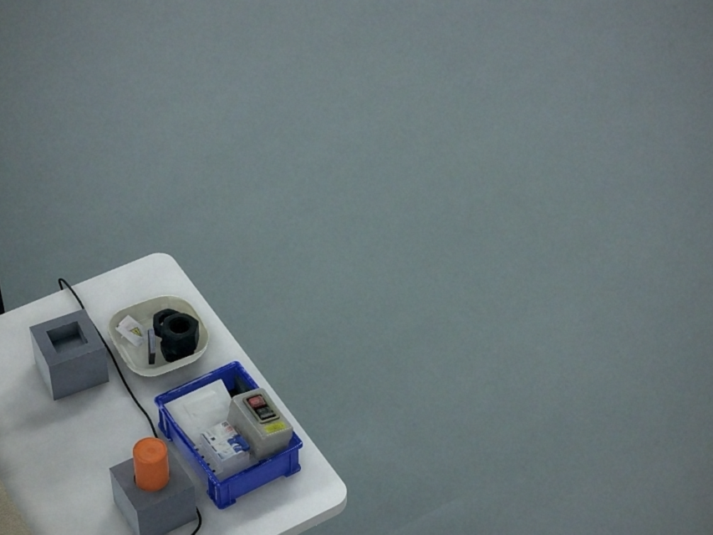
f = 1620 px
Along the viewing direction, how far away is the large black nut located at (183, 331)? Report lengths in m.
2.56 m
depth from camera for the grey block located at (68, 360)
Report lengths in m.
2.45 m
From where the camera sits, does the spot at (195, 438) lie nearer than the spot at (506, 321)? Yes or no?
yes
